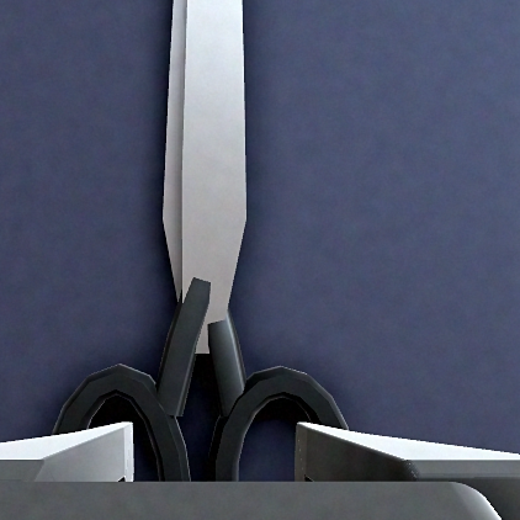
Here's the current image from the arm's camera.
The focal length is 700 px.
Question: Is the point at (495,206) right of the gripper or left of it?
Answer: Right

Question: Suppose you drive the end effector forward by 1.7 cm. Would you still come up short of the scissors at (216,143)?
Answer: Yes

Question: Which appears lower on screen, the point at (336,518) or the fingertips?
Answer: The point at (336,518)

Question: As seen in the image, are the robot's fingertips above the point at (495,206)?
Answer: No

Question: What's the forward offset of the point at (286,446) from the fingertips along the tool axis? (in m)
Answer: 0.028 m

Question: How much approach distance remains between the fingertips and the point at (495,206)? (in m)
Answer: 0.045 m

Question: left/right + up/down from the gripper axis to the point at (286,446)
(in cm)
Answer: 2.0 cm right, 1.3 cm down

